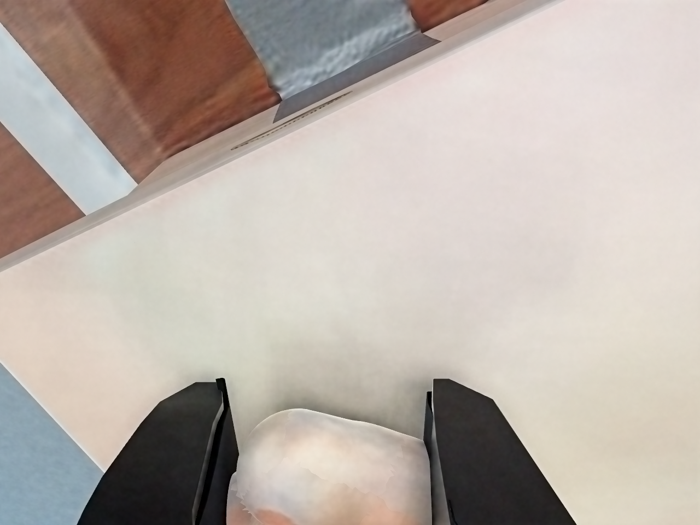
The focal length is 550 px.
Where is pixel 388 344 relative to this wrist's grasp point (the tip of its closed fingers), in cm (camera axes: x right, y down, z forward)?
(1.1, -1.6, 0.4)

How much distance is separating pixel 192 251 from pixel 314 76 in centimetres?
10.4

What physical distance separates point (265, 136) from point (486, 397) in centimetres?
5.7

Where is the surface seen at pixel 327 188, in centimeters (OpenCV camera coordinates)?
(-0.4, -1.2, 9.3)

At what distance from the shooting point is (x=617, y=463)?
121 millimetres

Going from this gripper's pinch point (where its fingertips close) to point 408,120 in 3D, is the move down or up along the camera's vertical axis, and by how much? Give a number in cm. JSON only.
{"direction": "up", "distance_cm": 5.4}

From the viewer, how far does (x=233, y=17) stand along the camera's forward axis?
17.5 cm

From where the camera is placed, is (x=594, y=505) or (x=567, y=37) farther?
(x=594, y=505)

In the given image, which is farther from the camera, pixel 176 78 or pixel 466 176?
pixel 176 78

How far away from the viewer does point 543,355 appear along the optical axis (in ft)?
0.352

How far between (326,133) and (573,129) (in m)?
0.039

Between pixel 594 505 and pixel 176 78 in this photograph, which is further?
pixel 176 78

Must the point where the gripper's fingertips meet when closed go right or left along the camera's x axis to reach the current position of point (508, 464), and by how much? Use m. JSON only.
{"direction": "right", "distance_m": 0.026}

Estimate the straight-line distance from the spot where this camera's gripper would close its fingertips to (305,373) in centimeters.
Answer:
1.3

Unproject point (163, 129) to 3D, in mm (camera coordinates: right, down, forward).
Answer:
(-65, -46, 192)

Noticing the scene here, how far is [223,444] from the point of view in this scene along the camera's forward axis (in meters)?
0.088

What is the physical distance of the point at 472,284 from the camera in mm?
100

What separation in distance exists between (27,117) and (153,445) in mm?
156

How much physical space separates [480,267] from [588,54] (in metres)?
0.038

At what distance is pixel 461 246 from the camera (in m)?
0.097

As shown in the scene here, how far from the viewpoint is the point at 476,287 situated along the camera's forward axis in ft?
0.330

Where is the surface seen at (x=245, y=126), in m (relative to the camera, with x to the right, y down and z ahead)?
(-0.033, -0.043, 0.175)

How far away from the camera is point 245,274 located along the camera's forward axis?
10.1cm

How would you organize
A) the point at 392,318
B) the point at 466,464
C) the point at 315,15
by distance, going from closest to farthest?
the point at 466,464
the point at 392,318
the point at 315,15

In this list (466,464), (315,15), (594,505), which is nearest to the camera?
(466,464)

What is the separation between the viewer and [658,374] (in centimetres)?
10.8

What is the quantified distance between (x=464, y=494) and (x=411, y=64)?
0.064 meters
